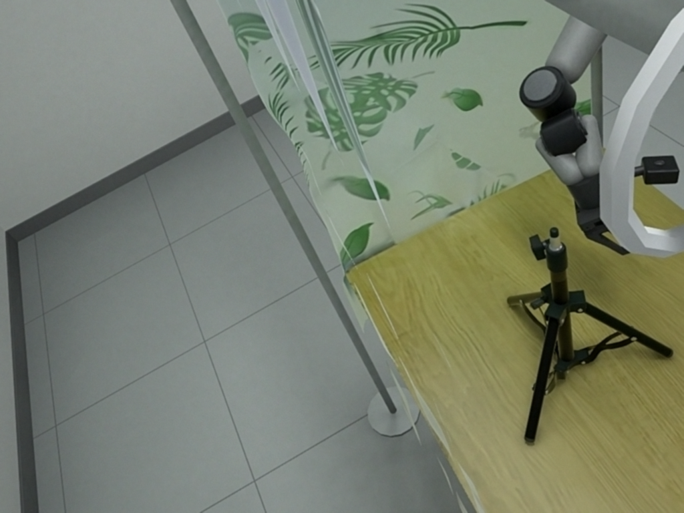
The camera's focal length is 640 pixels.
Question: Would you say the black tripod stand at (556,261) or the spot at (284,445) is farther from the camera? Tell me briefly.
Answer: The spot at (284,445) is further away.

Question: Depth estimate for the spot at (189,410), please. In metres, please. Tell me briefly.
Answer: Around 2.15 m.

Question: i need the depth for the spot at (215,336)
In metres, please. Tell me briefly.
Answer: The spot at (215,336) sits about 2.33 m away.

